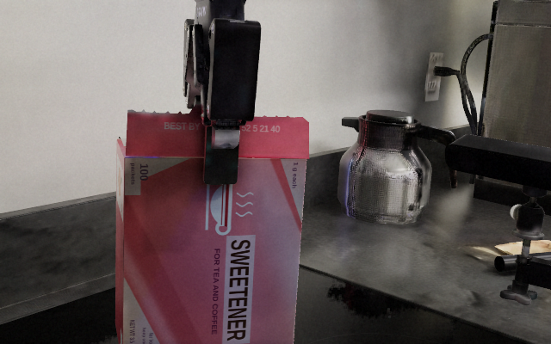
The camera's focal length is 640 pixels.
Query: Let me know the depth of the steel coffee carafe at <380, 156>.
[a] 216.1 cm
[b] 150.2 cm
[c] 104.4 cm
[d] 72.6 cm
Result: c
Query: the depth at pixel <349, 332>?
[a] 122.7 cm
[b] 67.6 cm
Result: b
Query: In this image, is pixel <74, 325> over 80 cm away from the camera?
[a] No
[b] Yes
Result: a
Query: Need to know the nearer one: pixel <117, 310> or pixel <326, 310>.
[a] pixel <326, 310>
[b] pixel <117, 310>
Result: b
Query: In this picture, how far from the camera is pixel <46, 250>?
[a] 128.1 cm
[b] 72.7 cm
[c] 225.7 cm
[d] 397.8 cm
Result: b
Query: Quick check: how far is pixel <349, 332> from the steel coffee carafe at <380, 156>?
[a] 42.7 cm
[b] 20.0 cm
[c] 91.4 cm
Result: a
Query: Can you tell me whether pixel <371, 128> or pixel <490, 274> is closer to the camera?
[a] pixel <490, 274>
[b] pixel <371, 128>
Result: a
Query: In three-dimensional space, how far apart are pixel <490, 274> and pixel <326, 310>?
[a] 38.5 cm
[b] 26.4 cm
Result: b
